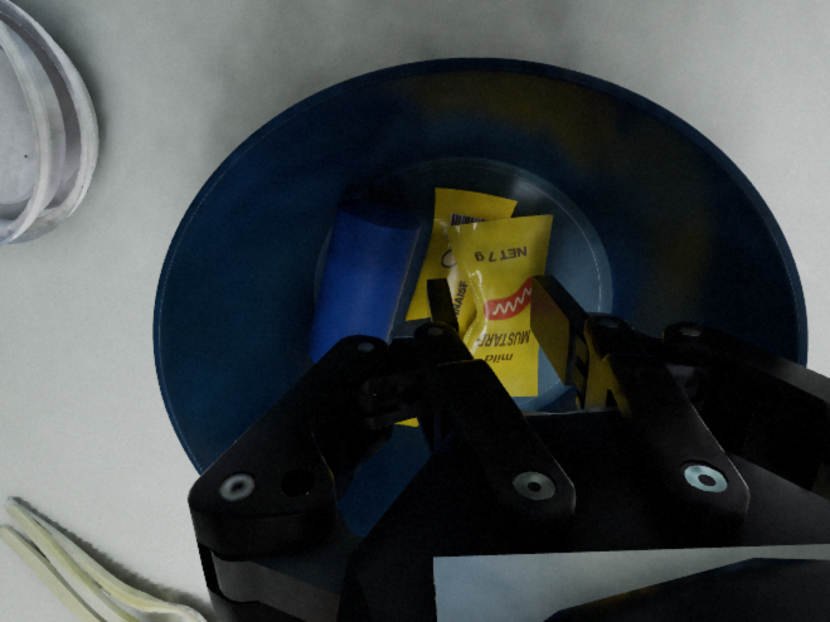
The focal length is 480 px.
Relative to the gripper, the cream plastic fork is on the left.
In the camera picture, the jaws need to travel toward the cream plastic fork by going down.
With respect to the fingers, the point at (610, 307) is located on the right.
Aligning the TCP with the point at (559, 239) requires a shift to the right.
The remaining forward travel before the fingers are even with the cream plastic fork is 3.3 cm.
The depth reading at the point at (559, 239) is 17.9 cm.
